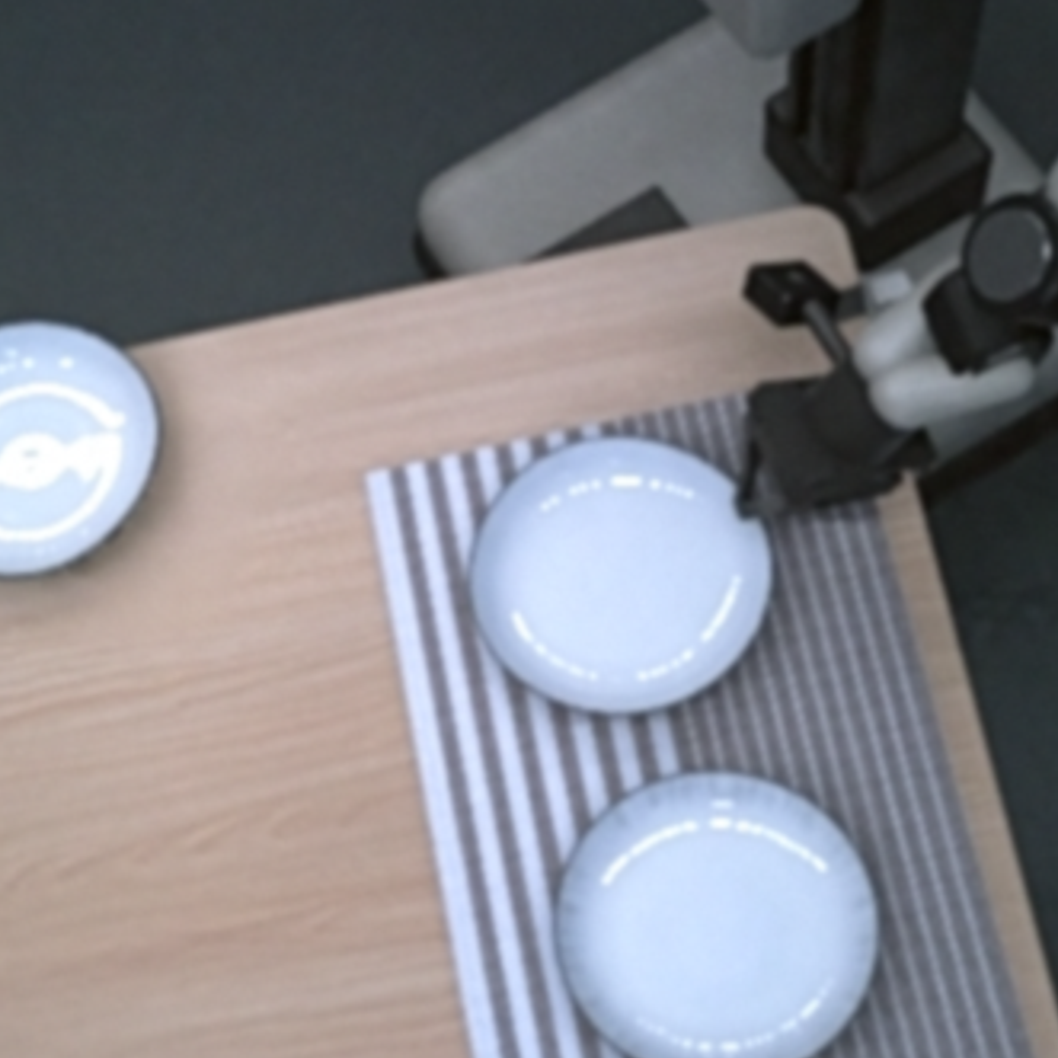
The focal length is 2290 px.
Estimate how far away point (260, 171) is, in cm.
234.3
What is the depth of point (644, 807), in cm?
132.7
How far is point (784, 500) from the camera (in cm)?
129.2
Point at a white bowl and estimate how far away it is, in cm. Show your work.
Location: (663, 893)
Opposite edges: (553, 928), (879, 928)
Size in pixels = 879 - 553 = 326 px
Physical size ~ 18.0 cm
Distance from the camera = focal length * physical size / size in pixels = 2290 * 18.0 / 326 = 126.4 cm
